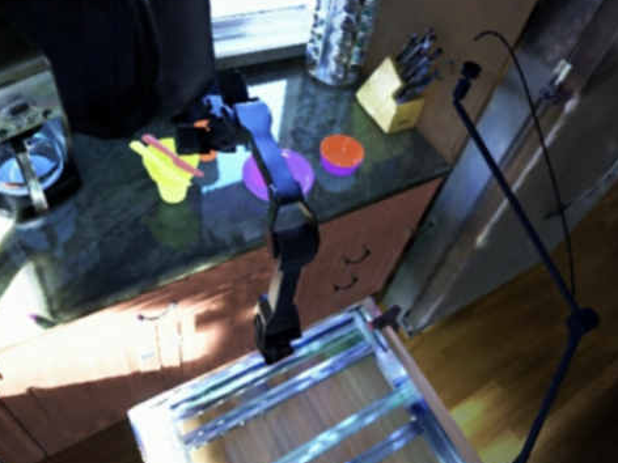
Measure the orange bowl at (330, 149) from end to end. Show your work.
Actual span ≈ 11.7 cm
Edge pixels: (321, 151), (363, 151)
Span in pixels = 363 - 321 = 42 px
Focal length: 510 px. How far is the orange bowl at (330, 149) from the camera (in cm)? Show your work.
Distance from the camera = focal length * actual span / span in pixels = 510 * 11.7 / 42 = 142.1 cm
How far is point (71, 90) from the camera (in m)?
1.27
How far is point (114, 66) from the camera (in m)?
1.31
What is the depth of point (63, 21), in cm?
115.0
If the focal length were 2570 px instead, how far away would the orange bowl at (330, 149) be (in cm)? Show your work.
Distance from the camera = focal length * actual span / span in pixels = 2570 * 11.7 / 42 = 715.9 cm
